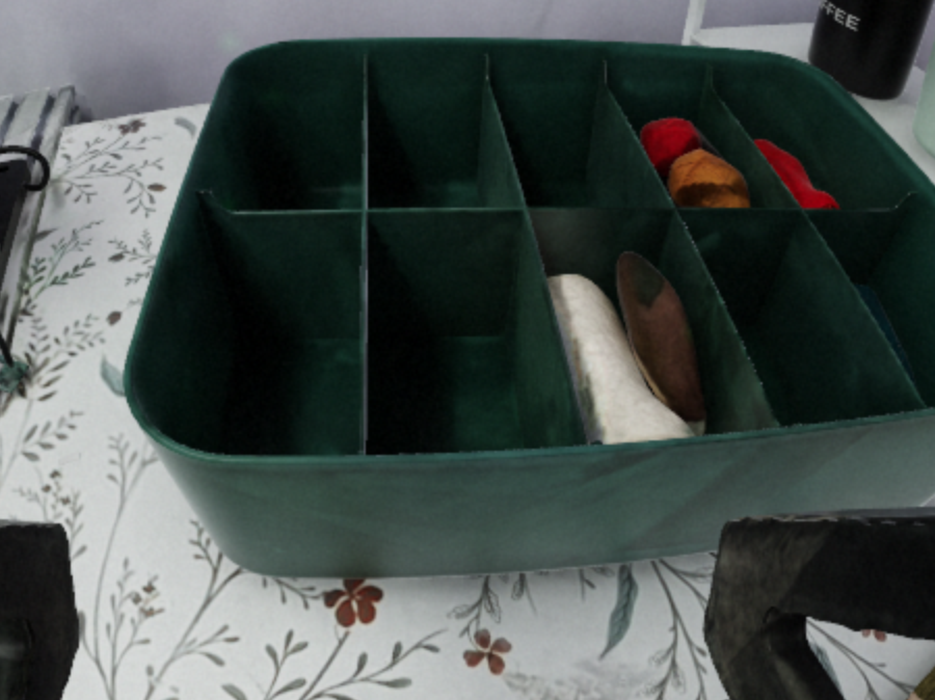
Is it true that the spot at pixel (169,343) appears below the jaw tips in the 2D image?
no
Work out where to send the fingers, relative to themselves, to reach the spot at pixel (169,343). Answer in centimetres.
6.6 centimetres to the left; 0.5 centimetres up; 14.5 centimetres forward
